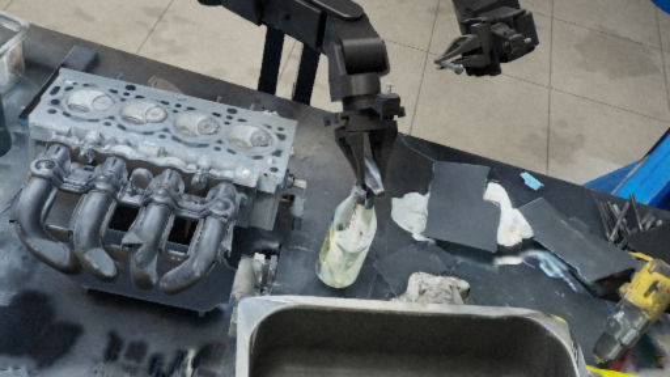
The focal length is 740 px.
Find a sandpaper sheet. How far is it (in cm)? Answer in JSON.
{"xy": [607, 261], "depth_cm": 130.1}
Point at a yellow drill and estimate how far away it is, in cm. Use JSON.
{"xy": [630, 320], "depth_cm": 116.3}
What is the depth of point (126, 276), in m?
1.07
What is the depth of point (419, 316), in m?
1.08
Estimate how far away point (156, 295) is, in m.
1.09
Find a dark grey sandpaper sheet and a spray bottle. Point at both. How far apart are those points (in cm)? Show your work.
Dark grey sandpaper sheet: at (470, 217), depth ≈ 135.8 cm
Spray bottle: at (339, 272), depth ≈ 116.6 cm
Difference in the image plane ≈ 25.3 cm
Depth difference = 135.8 - 116.6 = 19.2 cm
Total distance = √(difference in the image plane² + depth difference²) = √(25.3² + 19.2²) = 31.8 cm
